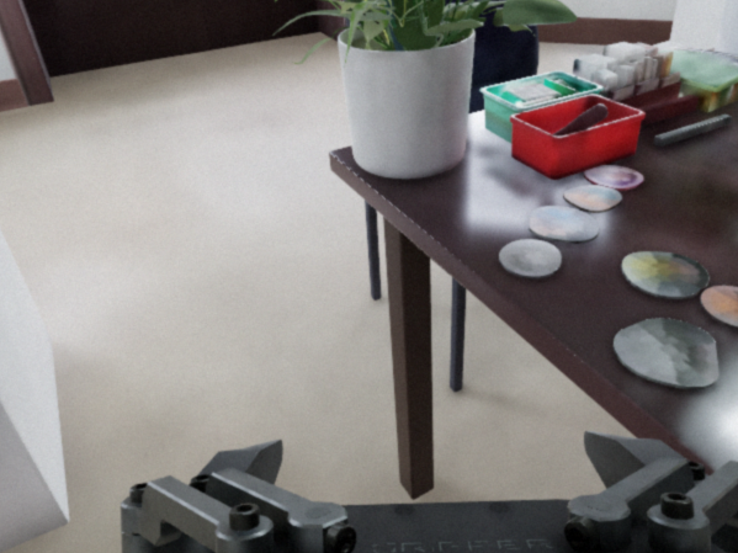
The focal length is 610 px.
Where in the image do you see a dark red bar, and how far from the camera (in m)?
[657, 108], 0.836 m

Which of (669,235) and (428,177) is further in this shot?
(428,177)

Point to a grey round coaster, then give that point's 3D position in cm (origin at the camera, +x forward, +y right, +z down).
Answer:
(656, 350), at (48.7, 23.0, 5.8)

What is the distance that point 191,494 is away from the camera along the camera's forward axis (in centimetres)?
13.0

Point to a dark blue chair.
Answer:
(458, 303)

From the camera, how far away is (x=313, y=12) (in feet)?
2.090

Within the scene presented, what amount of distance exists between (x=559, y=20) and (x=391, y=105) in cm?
20.3

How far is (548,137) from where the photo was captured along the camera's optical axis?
0.698m

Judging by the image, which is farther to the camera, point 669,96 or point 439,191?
point 669,96

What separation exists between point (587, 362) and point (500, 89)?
0.495m

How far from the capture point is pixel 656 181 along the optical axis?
71.2 cm

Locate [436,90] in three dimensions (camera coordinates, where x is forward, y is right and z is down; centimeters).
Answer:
(68.4, 7.9, -21.4)

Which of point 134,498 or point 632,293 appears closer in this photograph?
point 134,498

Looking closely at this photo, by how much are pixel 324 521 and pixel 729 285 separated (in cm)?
55.4

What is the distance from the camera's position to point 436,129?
2.347ft

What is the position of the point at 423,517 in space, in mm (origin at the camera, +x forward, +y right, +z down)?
(129, 11, 49)

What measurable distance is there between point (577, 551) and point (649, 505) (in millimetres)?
22

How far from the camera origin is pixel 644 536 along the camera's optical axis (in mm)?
116

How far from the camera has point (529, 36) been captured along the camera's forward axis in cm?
127.5

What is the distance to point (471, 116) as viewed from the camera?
91.0 cm
